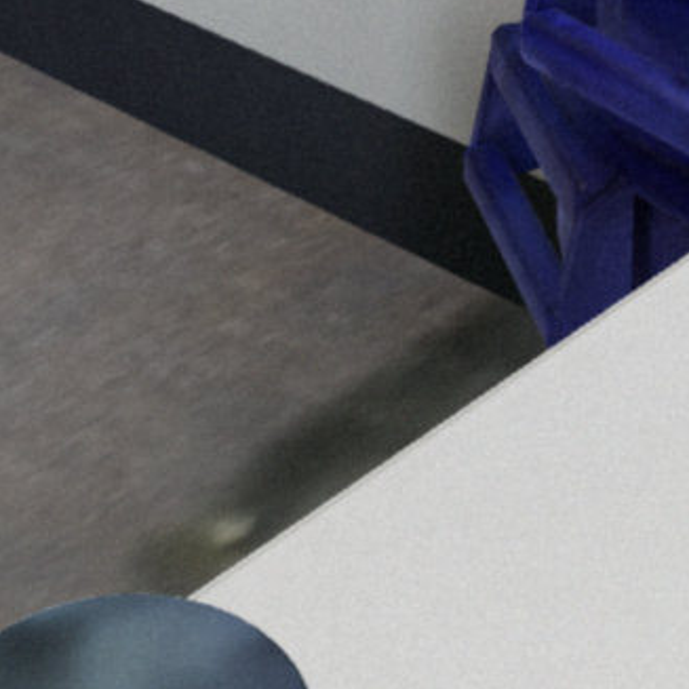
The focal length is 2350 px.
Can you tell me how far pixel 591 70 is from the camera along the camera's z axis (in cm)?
111.7

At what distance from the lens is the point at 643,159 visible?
1.137m

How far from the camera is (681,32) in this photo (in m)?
1.117

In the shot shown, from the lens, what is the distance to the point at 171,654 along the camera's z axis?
10.11 inches

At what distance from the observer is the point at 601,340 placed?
684mm

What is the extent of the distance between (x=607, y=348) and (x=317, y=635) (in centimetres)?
14.6

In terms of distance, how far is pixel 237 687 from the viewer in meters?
0.252

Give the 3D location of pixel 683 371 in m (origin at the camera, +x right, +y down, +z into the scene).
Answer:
(0.097, 0.008, 0.670)

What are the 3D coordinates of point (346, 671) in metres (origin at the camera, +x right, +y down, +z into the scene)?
(0.001, 0.080, 0.573)

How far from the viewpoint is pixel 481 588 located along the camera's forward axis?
0.597 metres

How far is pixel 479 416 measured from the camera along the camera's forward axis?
656mm

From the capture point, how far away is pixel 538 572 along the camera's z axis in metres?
0.601

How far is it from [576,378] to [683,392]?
31mm

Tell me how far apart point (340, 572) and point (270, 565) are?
0.72 inches

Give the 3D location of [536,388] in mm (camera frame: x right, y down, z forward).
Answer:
(54, 13, 666)
